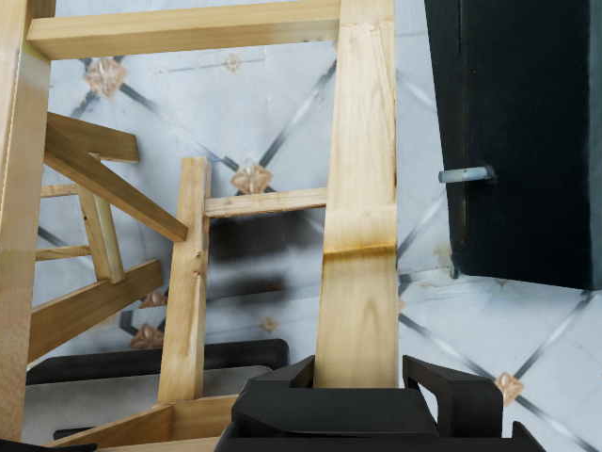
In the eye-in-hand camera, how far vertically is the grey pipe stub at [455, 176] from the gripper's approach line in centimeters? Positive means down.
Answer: -14.9
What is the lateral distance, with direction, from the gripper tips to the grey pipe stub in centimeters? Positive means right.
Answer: +18.5
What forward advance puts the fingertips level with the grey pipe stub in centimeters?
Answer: 32.2
